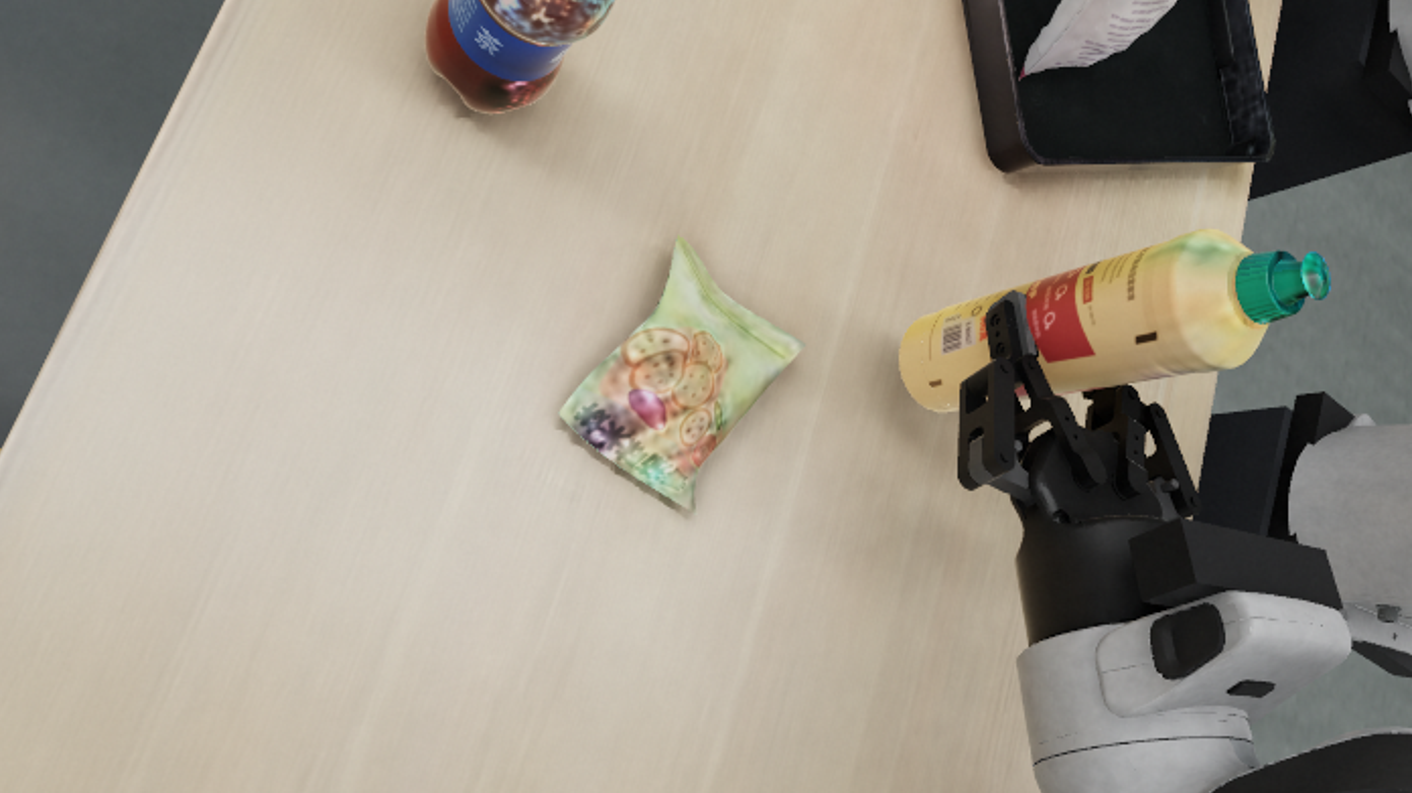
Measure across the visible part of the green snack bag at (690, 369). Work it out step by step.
True size ≈ 11.2 cm
Endpoints: (624, 468), (736, 303)
Size in pixels = √((736 - 624)² + (468 - 303)²) = 199 px
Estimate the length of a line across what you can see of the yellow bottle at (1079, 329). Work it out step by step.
True size ≈ 5.7 cm
Endpoints: (1068, 269), (1091, 389)
Size in pixels = √((1091 - 1068)² + (389 - 269)²) = 122 px
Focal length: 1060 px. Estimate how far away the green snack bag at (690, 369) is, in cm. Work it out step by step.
Depth = focal length × true size / size in pixels = 1060 × 11.2 / 199 = 59.7 cm
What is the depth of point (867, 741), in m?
0.618
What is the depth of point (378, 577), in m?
0.485
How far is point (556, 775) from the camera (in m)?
0.520
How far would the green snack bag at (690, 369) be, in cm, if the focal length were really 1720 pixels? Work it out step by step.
Depth = focal length × true size / size in pixels = 1720 × 11.2 / 199 = 96.8 cm
